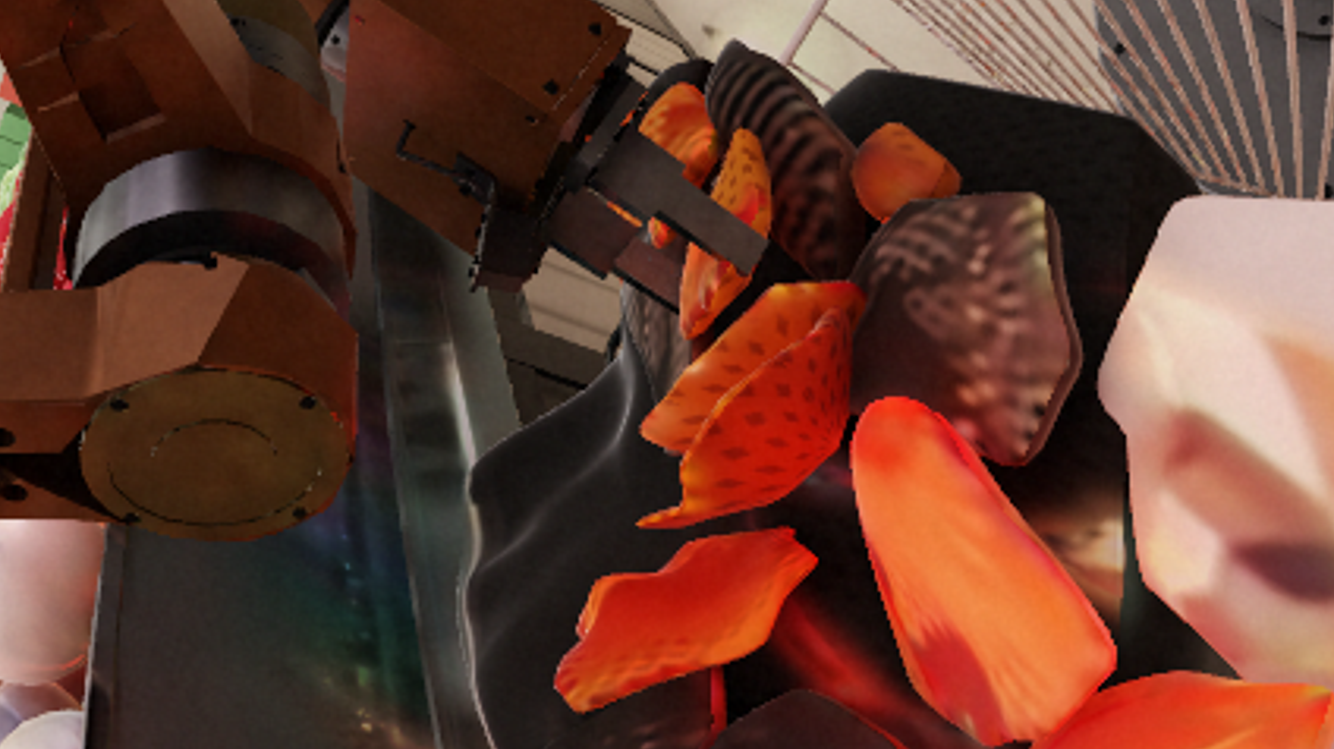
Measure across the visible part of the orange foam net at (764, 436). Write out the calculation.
Real size: about 9.2 cm
Edge pixels: (657, 528), (852, 361)
Size in the image = sqrt((852 - 657)^2 + (528 - 361)^2) = 257 px
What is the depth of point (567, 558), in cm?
52.1
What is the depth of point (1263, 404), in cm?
34.1
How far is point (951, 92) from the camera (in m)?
0.476
